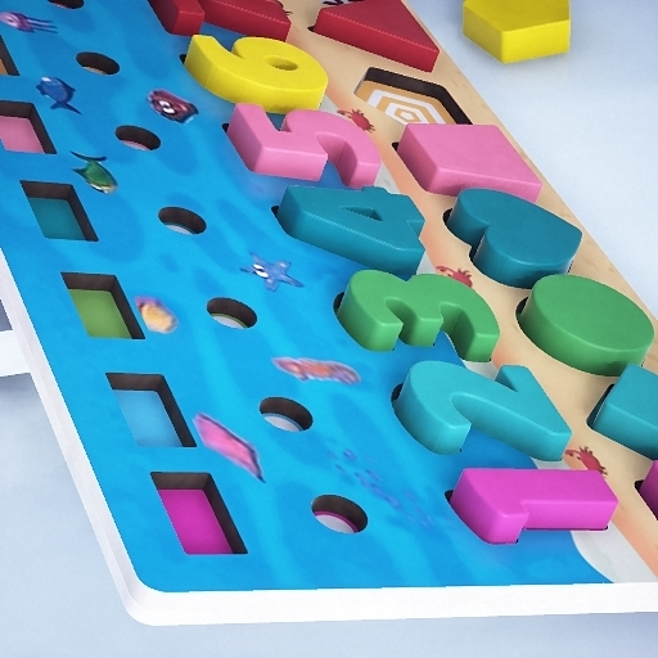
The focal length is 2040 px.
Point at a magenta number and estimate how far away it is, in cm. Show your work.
Pixel: (497, 518)
Opposite edges: (532, 530), (533, 469)
Span in pixels = √((533 − 532)² + (530 − 469)²) = 61 px
True span ≈ 1.4 cm
Depth = focal length × true span / span in pixels = 2040 × 1.4 / 61 = 46.8 cm
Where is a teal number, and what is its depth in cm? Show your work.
Pixel: (451, 399)
Opposite edges: (396, 404), (560, 415)
Span in pixels = √((560 − 396)² + (415 − 404)²) = 164 px
True span ≈ 3.8 cm
Depth = focal length × true span / span in pixels = 2040 × 3.8 / 164 = 47.3 cm
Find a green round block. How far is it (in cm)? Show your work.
Pixel: (587, 319)
Opposite edges: (529, 296), (646, 354)
Span in pixels = √((646 − 529)² + (354 − 296)²) = 131 px
True span ≈ 3.2 cm
Depth = focal length × true span / span in pixels = 2040 × 3.2 / 131 = 49.8 cm
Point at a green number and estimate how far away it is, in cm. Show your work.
Pixel: (369, 297)
Opposite edges: (339, 305), (497, 322)
Span in pixels = √((497 − 339)² + (322 − 305)²) = 159 px
True span ≈ 3.9 cm
Depth = focal length × true span / span in pixels = 2040 × 3.9 / 159 = 50.0 cm
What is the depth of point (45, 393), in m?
0.431
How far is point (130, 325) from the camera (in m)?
0.458
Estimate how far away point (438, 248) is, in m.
0.527
